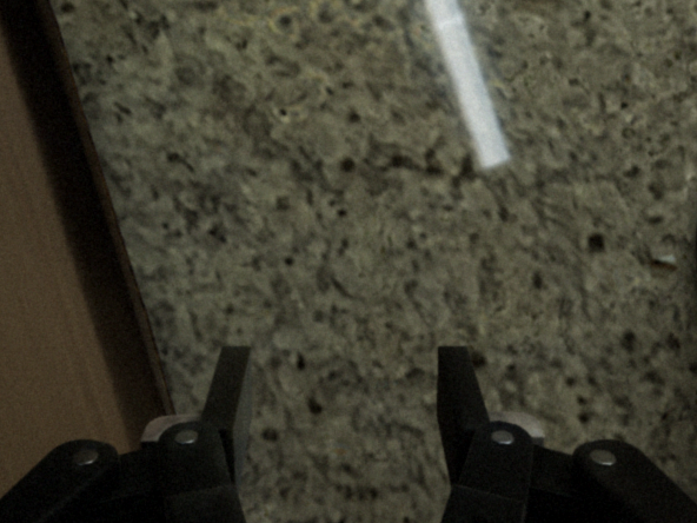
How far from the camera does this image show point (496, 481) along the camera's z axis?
0.132 meters

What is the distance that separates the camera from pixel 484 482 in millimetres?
132

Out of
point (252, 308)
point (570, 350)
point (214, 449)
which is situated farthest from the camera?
point (570, 350)

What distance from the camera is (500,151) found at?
374 millimetres

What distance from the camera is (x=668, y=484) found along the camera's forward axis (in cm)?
13.1

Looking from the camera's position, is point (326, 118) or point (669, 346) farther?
point (669, 346)

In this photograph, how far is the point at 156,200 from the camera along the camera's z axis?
34.4 centimetres

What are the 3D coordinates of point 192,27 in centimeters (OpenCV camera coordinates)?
(-7.3, -11.0, 34.5)

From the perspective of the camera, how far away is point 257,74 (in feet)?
1.150

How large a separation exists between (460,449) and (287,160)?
0.740 feet

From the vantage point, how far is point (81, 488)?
0.131 m

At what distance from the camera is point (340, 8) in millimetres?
357

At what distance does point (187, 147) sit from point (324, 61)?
0.256 ft

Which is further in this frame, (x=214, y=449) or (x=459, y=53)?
(x=459, y=53)

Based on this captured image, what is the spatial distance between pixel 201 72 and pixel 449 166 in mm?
129

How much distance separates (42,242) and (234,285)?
0.089 metres

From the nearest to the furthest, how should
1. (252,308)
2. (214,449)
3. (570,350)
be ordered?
(214,449) → (252,308) → (570,350)

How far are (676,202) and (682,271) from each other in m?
0.037

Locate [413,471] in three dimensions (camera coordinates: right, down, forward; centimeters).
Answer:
(3.3, 10.6, 37.0)

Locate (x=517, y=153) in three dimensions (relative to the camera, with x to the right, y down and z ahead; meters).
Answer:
(0.086, -0.055, 0.375)

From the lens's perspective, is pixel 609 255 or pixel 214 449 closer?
pixel 214 449

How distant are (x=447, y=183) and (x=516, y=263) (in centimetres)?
5.5

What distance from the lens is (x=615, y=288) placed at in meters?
0.387
